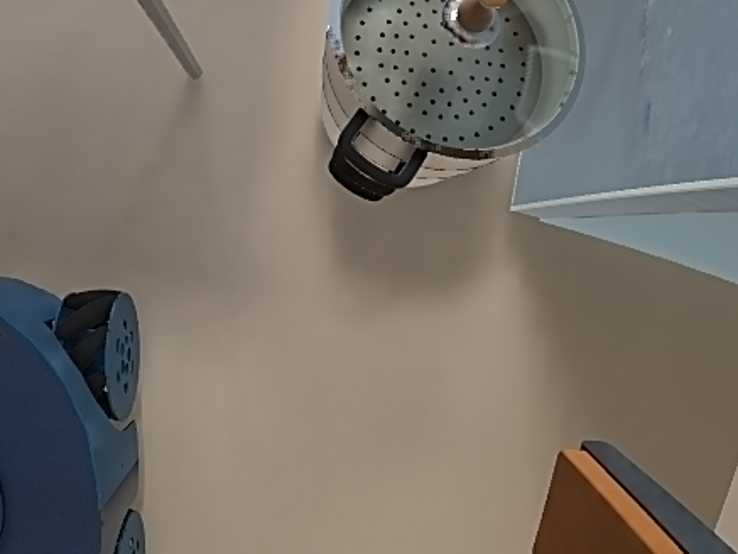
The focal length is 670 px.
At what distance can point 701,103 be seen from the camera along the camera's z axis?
0.514 meters

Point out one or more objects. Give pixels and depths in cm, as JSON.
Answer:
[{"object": "steamer tier", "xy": [379, 134], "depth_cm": 69.9}]

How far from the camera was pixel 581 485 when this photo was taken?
0.066 m

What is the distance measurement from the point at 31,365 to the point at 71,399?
2.57 inches

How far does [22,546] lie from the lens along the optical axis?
2.399ft

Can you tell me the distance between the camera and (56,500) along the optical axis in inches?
28.90

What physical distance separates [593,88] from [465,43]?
23.0cm

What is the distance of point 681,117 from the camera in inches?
21.50

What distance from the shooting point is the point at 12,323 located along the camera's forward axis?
28.34 inches

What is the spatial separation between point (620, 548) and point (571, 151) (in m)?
0.796

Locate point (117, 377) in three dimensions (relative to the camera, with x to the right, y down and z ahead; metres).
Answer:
(-0.343, 0.133, 0.867)

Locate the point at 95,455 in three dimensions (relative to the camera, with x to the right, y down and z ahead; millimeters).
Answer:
(-330, 212, 745)

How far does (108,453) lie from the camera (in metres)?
0.798

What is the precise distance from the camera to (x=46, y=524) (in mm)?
734
